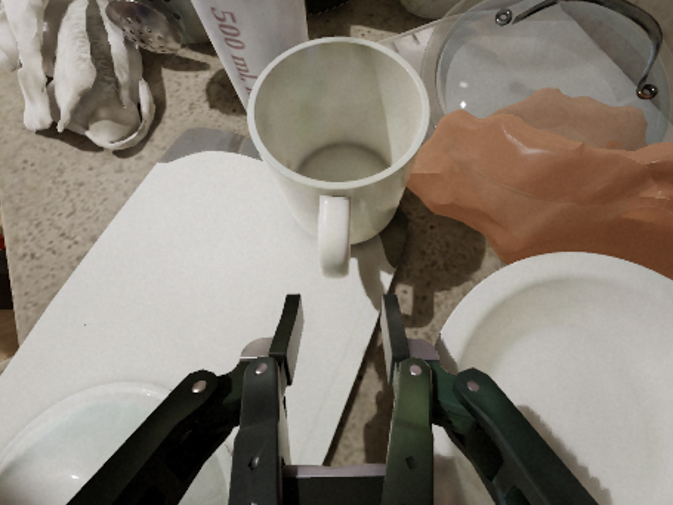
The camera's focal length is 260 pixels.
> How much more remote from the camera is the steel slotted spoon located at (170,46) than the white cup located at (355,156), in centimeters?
4.4cm.
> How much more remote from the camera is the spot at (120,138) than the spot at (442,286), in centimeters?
4.0cm.
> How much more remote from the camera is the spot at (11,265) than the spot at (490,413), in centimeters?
16.2cm.
